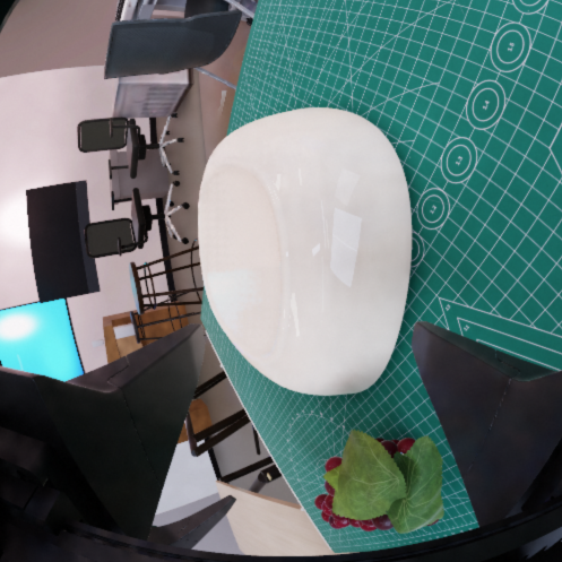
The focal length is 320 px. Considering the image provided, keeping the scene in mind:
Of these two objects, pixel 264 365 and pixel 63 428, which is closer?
pixel 63 428

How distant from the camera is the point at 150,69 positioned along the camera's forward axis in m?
1.130

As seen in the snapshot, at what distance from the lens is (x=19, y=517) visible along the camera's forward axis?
32 millimetres

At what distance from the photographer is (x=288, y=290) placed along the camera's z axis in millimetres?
185

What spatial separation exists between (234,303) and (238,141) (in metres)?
0.126

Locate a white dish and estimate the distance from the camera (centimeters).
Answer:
(276, 265), 19.1 centimeters

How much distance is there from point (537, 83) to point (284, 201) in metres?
0.146

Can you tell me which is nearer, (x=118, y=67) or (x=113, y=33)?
(x=113, y=33)

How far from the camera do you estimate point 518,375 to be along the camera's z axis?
5.8 centimetres

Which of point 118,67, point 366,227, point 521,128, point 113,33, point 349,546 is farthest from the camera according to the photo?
point 118,67

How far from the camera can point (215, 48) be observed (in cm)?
109.7

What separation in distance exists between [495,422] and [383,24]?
0.696 ft

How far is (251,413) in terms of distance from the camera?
0.453m

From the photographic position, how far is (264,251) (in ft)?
0.660

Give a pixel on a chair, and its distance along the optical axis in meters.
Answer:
[199, 42], 1.007 meters

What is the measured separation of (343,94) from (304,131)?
53mm

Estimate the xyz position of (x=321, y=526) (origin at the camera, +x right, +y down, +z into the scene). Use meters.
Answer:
(0.052, 0.327, 0.341)

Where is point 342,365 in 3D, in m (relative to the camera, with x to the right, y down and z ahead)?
(0.038, 0.053, 0.196)

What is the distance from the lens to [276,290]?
0.646 feet
